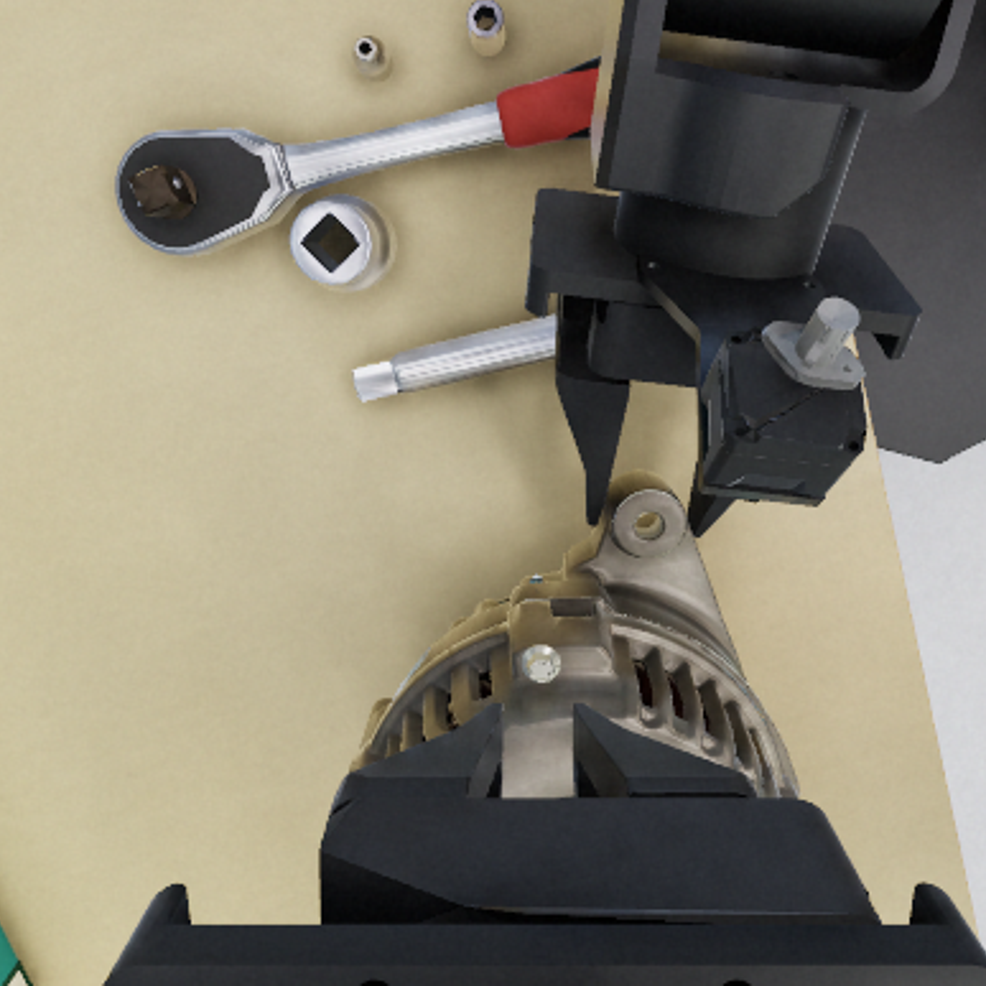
Left/right offset of the small silver hex socket at <485, 6> with respect to the end effector in mm? Just the number. Positive means right. -15
From the fingertips, how would one move along the gripper's axes to arrive at the long silver extension bar at <414, 368> in mm? Just the number. Positive means right and up and forward. -43, 68, 131
How far apart are the jaw tips and the silver socket at <368, 238> in mm? Just the number. 166
How far do you have to raise or lower the gripper, in its own frame, to point straight at the small silver hex socket at <485, 6> in mm? Just the number. Positive means up. 184
closer to the fingers: the spot at <419, 263> or the grey alternator at <676, 600> grey alternator at <676, 600>
How far forward is the small silver hex socket at <485, 6>, measured from the fingertips along where the gripper points in mm? Just the number. 122
